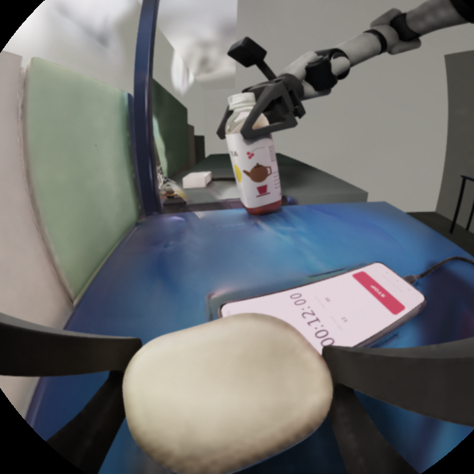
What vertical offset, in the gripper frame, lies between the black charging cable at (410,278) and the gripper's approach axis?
Up by 5 millimetres.
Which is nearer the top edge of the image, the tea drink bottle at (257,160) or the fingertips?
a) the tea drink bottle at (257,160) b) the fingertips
a) the tea drink bottle at (257,160)
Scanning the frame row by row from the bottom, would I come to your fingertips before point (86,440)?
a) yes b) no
b) no
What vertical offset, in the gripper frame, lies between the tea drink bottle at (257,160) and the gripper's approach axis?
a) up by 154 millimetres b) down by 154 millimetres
a) up by 154 millimetres
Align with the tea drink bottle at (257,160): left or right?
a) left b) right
b) right
